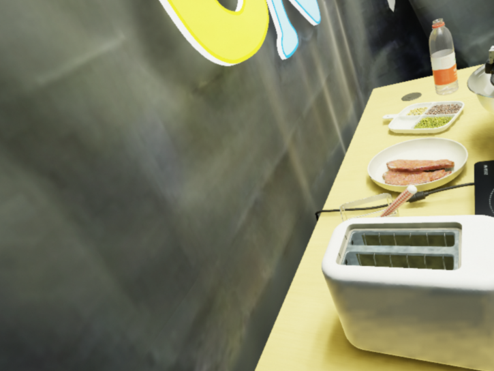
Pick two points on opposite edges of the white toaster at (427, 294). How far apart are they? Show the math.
Physical size ≈ 20.2 cm
Edge pixels: (416, 359), (442, 215)
Size in pixels = √((442 - 416)² + (359 - 215)²) = 146 px
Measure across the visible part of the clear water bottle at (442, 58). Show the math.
Physical size ≈ 22.4 cm
Edge pixels: (438, 19), (447, 94)
Size in pixels = √((447 - 438)² + (94 - 19)²) = 76 px
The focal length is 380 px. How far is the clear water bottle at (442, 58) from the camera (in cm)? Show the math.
Distance = focal length · physical size / size in pixels = 380 · 22.4 / 76 = 112.0 cm
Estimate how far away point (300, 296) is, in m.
0.729
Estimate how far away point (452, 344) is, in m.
0.485
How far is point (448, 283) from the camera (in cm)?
43.8
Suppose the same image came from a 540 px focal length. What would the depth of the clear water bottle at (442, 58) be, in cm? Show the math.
Distance = focal length · physical size / size in pixels = 540 · 22.4 / 76 = 159.2 cm
